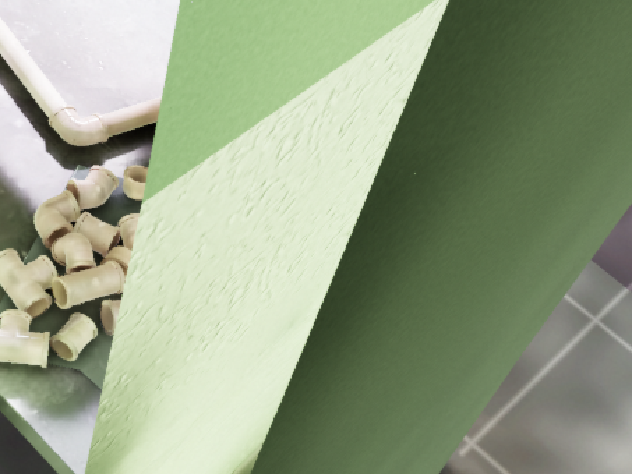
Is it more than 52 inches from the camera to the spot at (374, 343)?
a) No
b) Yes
a) No
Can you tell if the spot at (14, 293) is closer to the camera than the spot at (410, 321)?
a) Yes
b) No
b) No
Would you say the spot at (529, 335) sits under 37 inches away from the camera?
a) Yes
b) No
b) No
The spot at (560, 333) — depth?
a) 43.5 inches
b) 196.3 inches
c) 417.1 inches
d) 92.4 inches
d) 92.4 inches
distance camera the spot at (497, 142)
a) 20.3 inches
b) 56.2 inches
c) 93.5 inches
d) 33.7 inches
a) 20.3 inches
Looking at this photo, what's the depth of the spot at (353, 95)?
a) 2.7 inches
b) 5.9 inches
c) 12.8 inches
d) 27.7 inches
d) 27.7 inches
